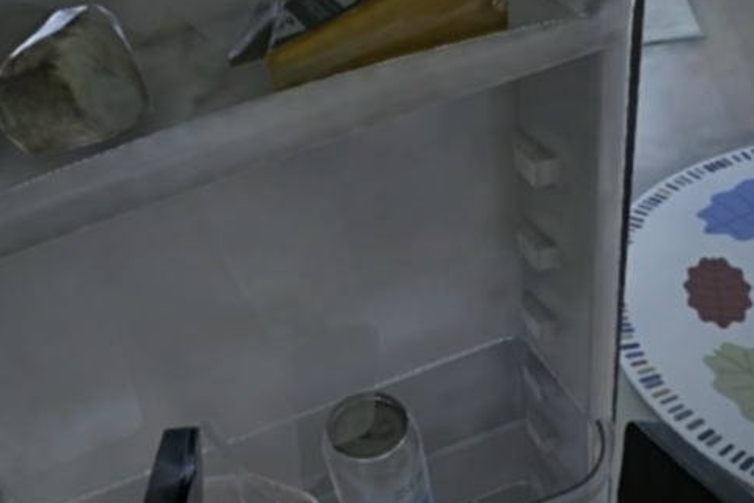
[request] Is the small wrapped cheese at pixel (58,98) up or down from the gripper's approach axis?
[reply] up
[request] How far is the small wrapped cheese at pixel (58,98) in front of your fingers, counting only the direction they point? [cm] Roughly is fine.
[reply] 14 cm
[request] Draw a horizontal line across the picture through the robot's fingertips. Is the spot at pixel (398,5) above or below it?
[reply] above
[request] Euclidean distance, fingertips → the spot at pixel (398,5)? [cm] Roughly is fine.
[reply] 17 cm
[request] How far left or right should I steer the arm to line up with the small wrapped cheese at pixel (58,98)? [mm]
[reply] 102 mm to the left
